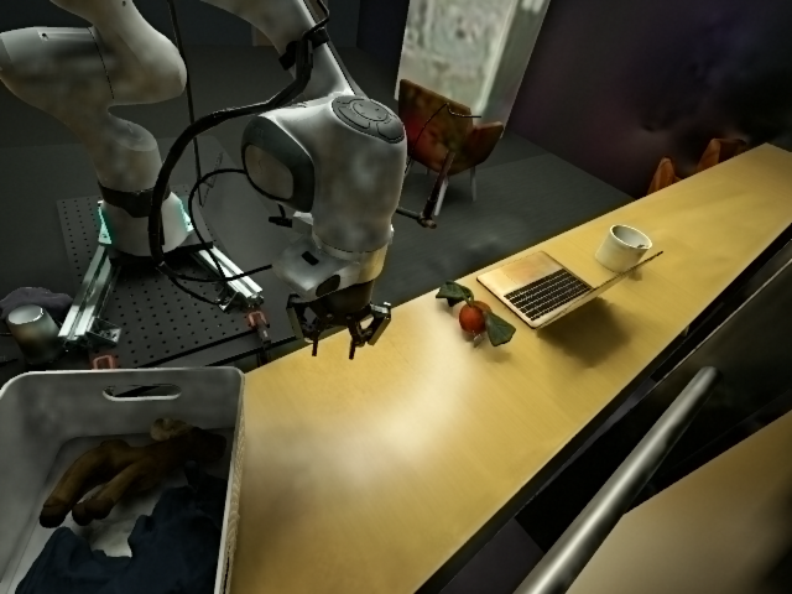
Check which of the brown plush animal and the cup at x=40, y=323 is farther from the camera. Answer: cup
